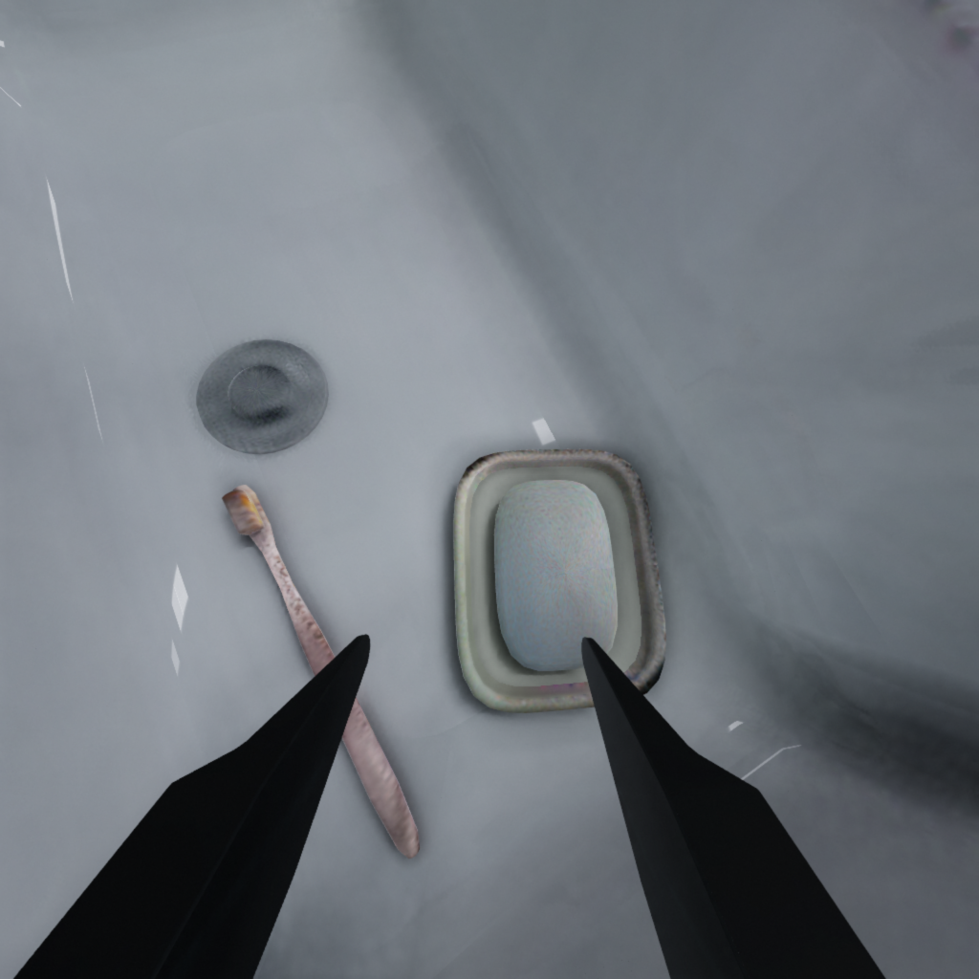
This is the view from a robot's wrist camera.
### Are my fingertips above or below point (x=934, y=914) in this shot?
Above

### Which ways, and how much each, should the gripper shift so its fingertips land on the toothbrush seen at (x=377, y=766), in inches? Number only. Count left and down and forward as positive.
(1.9, 4.0, 1.2)

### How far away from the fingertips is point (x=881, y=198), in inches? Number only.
6.8

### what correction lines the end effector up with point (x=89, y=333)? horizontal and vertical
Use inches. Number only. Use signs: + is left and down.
(8.1, -3.4)

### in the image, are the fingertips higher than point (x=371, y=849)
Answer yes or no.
Yes

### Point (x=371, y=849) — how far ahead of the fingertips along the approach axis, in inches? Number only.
0.8

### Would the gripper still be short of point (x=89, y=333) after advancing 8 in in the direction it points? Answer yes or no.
No

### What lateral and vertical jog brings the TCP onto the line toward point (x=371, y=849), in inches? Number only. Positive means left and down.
(1.9, 5.4)

